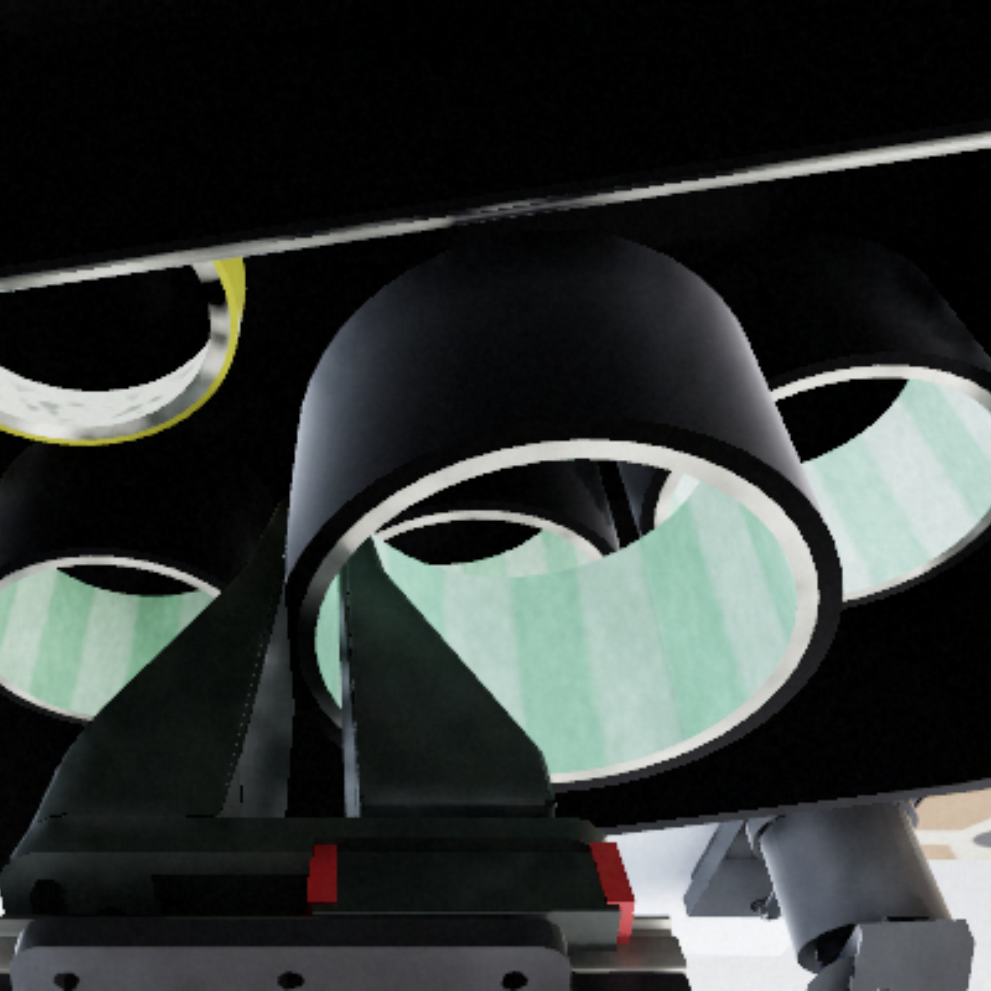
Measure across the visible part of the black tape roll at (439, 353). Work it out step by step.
Real size ≈ 9.8 cm
Edge pixels: (564, 231), (564, 792)
Size in pixels = 792 - 231 = 561 px
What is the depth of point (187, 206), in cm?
15.4
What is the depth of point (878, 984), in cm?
35.7
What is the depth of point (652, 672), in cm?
18.5
